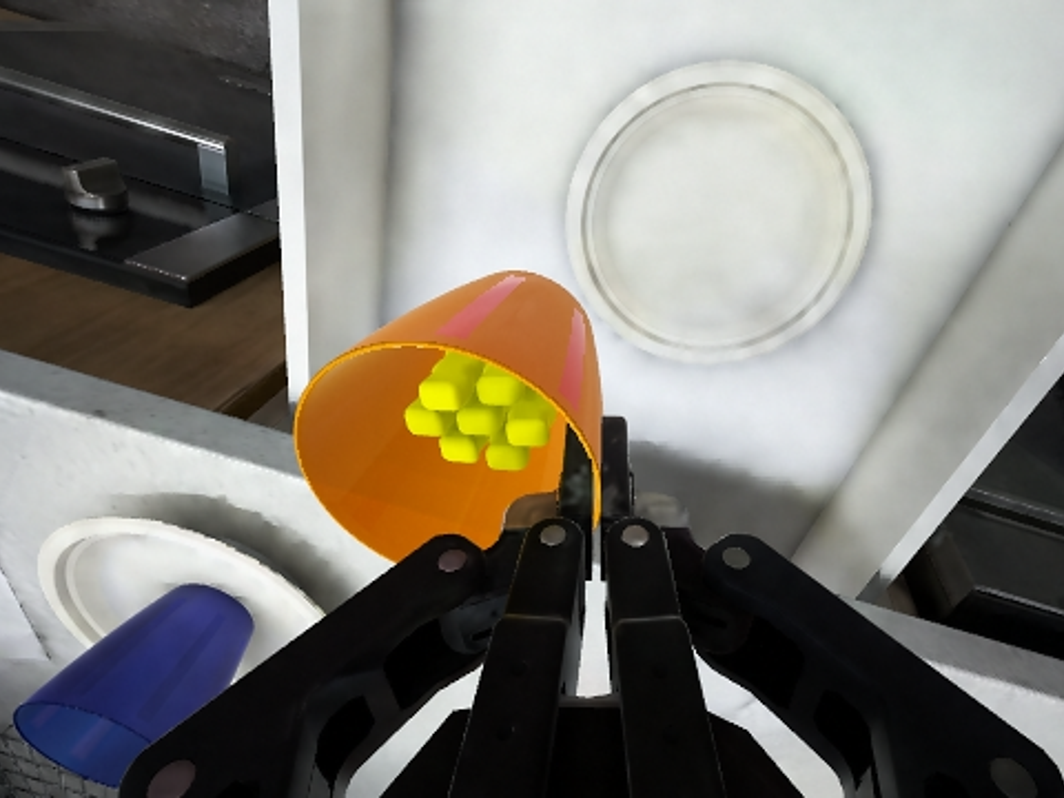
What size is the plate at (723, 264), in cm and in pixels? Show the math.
Real size ≈ 17.5 cm
Opposite edges: (607, 324), (830, 102)
Size in the image = √((830 - 607)² + (324 - 102)²) = 315 px
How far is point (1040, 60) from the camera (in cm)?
29.6
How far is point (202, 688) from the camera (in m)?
0.29
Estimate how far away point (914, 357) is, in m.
0.39
